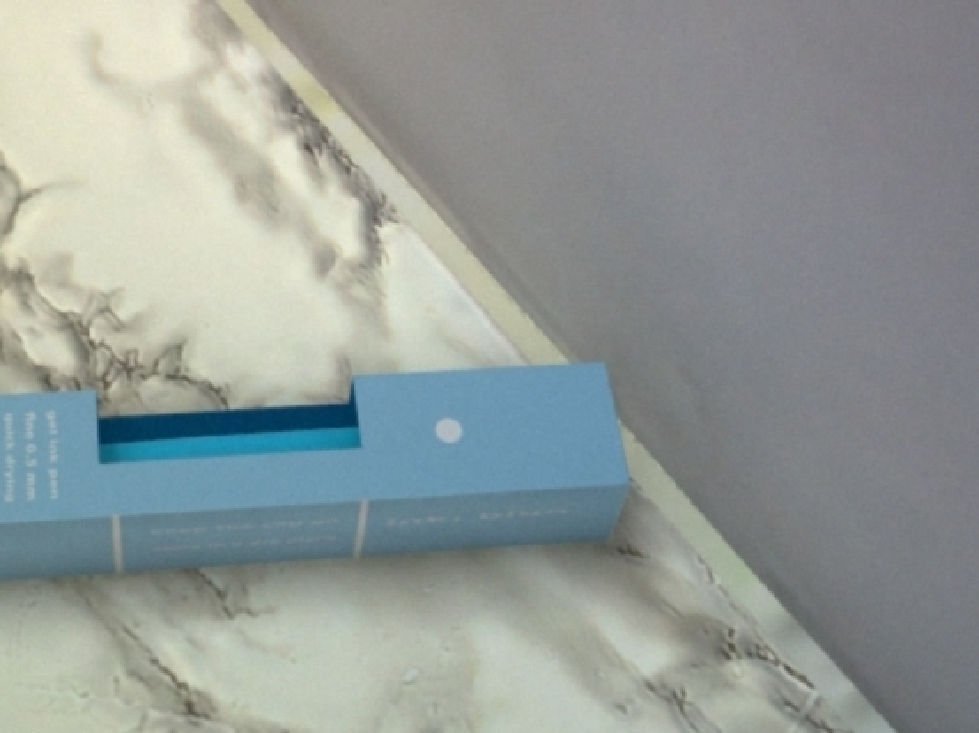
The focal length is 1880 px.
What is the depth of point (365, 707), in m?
0.454
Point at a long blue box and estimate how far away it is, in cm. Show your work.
Position in the image: (530, 425)
Edges: (279, 407), (288, 561)
Apparent size = sqrt((288 - 279)^2 + (561 - 407)^2) = 154 px
Actual size ≈ 3.9 cm
Distance from the camera = focal length * actual size / apparent size = 1880 * 3.9 / 154 = 47.6 cm
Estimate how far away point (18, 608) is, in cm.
46.1
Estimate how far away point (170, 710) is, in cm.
45.0
